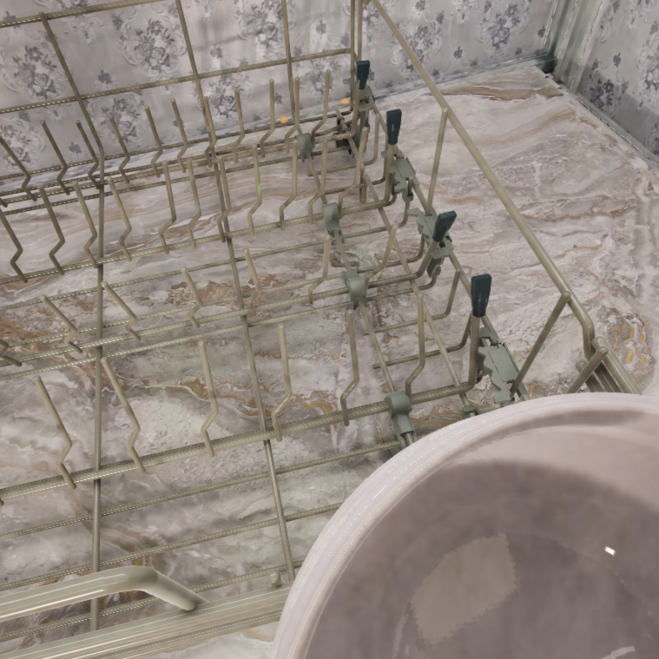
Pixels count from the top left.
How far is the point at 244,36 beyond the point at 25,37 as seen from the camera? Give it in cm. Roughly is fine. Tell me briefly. Around 7 cm deeper.
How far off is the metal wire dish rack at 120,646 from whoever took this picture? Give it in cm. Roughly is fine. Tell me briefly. Maybe 17 cm.
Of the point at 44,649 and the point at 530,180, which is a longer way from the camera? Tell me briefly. My answer is the point at 530,180.
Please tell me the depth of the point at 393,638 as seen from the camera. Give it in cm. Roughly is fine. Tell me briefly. Close to 12 cm.
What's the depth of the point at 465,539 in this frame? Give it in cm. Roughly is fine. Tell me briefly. Somewhere near 13 cm.
